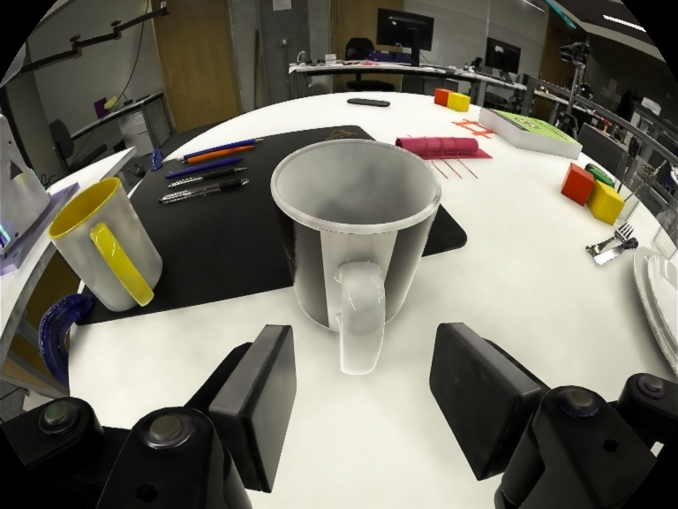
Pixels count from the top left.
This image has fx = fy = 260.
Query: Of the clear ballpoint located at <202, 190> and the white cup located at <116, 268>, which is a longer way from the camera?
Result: The clear ballpoint
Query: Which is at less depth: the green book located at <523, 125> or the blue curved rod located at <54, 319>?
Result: The blue curved rod
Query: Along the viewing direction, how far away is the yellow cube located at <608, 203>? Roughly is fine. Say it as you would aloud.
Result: Twenty-five centimetres
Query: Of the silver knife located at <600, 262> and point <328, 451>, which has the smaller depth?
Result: Point <328, 451>
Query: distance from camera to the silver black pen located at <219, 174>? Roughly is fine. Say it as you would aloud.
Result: Thirty-four centimetres
